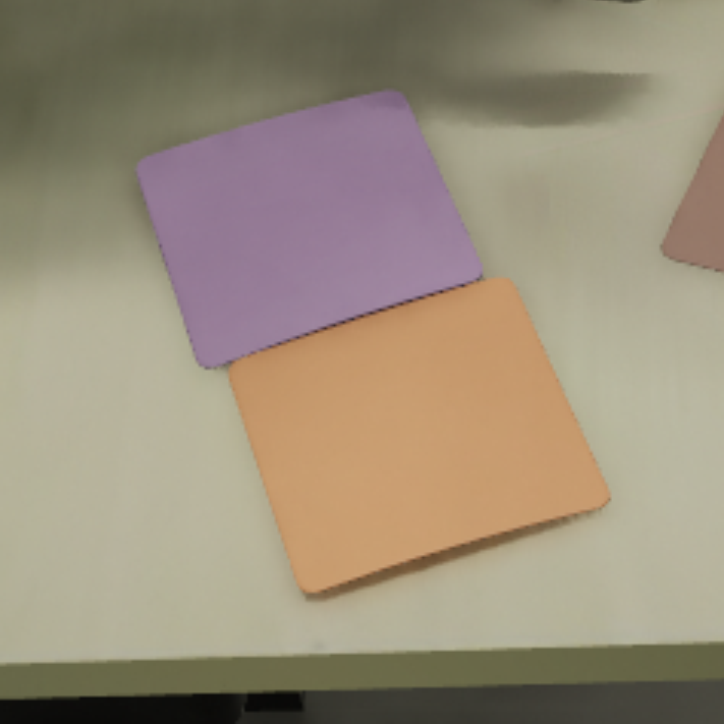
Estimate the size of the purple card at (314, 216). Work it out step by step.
Actual span ≈ 10.0 cm
Endpoints: (165, 266), (442, 175)
Span in pixels = √((442 - 165)² + (266 - 175)²) = 292 px
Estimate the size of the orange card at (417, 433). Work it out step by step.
Actual span ≈ 9.9 cm
Endpoints: (263, 485), (561, 386)
Span in pixels = √((561 - 263)² + (485 - 386)²) = 314 px
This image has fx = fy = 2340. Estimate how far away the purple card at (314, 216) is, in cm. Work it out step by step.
Depth = focal length · actual span / span in pixels = 2340 · 10.0 / 292 = 80.1 cm
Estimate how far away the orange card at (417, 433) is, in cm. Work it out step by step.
Depth = focal length · actual span / span in pixels = 2340 · 9.9 / 314 = 73.8 cm
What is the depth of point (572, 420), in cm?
72.6
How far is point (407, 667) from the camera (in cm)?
69.1
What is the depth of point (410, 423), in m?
0.734
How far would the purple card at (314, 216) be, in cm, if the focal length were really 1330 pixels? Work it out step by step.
Depth = focal length · actual span / span in pixels = 1330 · 10.0 / 292 = 45.5 cm
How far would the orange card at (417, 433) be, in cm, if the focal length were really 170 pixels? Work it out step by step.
Depth = focal length · actual span / span in pixels = 170 · 9.9 / 314 = 5.4 cm
